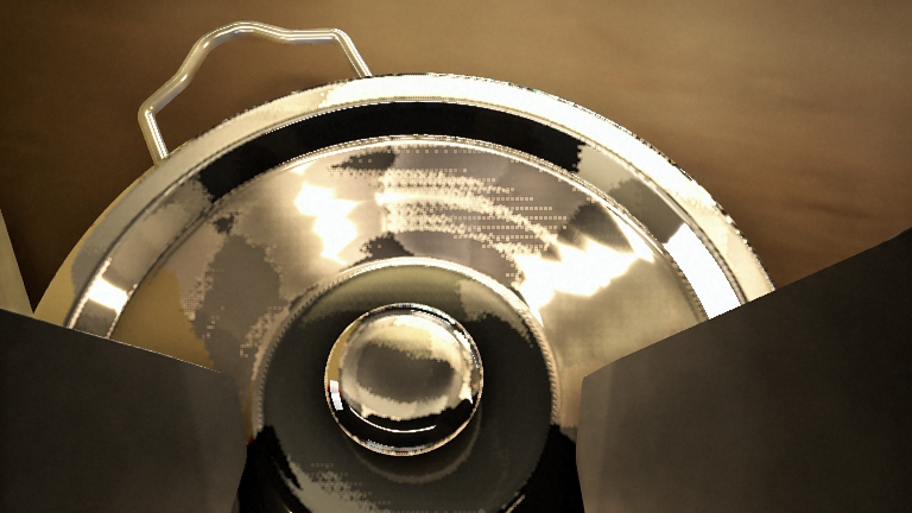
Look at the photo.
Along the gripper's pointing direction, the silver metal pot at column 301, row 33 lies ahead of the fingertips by six centimetres.
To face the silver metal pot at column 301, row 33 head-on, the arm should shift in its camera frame up.
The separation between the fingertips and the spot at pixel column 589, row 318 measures three centimetres.
